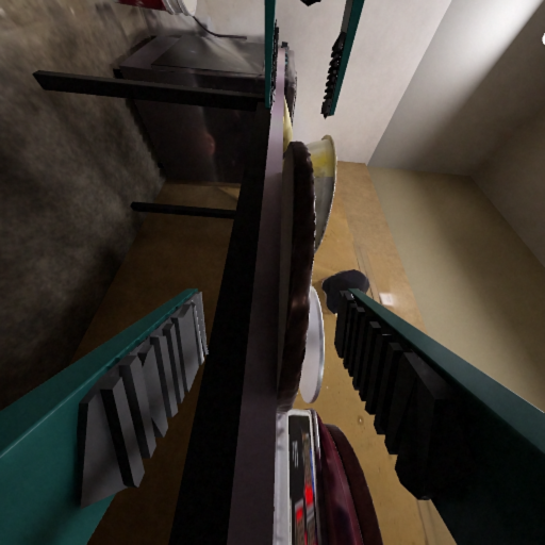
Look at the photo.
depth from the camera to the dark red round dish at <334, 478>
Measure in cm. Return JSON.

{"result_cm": 26.7}

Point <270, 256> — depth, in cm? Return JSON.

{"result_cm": 17.2}

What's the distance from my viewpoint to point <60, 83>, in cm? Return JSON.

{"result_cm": 61.4}

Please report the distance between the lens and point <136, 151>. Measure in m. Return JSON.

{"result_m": 1.078}

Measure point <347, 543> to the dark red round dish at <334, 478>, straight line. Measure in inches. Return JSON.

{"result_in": 2.1}

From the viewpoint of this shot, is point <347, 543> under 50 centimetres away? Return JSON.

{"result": true}

